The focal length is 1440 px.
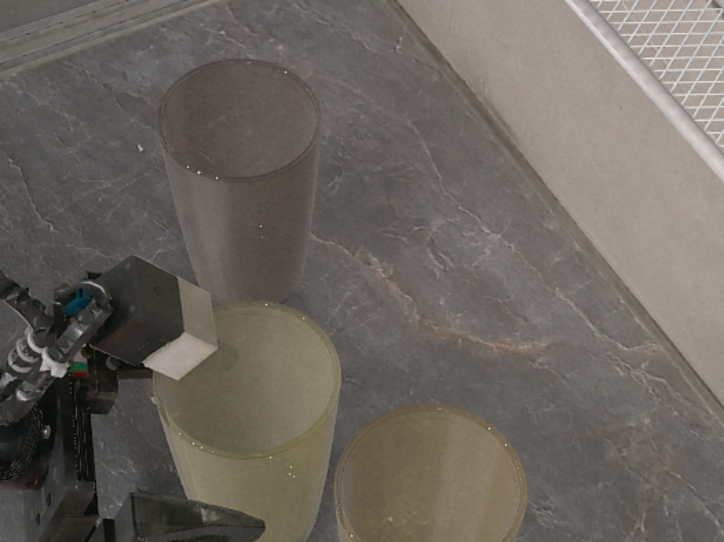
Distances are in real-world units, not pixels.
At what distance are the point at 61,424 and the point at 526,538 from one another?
0.263 metres

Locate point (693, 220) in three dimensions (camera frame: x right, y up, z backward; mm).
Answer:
(187, 28, -801)

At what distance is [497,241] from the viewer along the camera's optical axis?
88.2cm

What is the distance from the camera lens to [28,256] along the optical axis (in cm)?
86.8

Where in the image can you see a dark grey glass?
[230,128]

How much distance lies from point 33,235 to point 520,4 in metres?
0.327

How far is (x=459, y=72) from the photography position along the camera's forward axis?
979 mm

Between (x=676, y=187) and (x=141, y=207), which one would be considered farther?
(x=141, y=207)

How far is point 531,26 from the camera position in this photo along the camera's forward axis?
885 mm

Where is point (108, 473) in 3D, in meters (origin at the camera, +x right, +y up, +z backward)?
(-0.136, -0.109, -0.784)

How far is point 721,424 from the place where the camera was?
0.808 meters

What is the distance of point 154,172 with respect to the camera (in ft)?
2.981

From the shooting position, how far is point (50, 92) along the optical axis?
945 millimetres

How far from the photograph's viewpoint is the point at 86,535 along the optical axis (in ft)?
2.151

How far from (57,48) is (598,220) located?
1.280 ft

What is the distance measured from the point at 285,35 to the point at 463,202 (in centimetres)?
18.3
